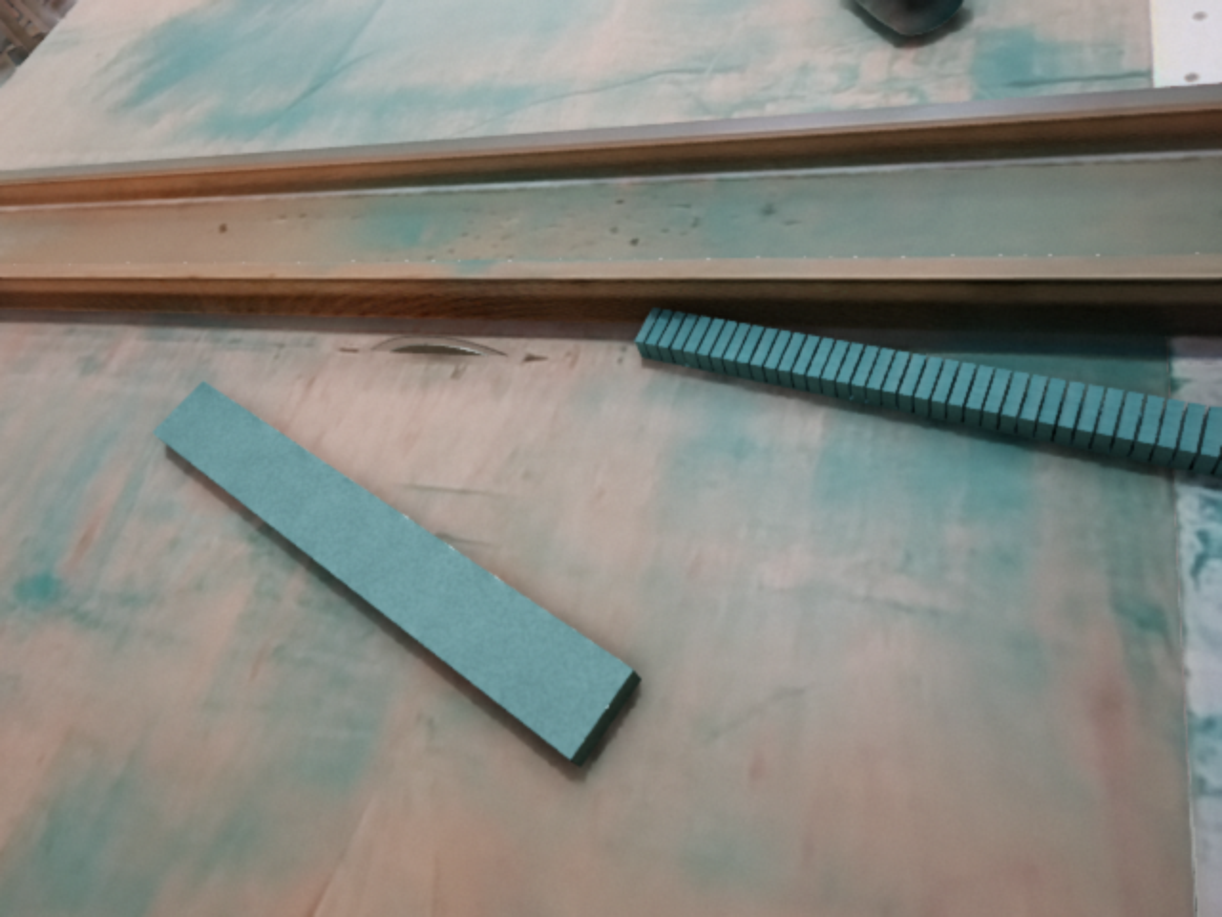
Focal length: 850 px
### What's the distance between the saw blade at (426, 346) and the plain green board at (220, 440)? Roughly is fine.
~6 in

### Set the gripper width for the plain green board at (220, 440): how wide is it? Roughly is fine.
~2 in

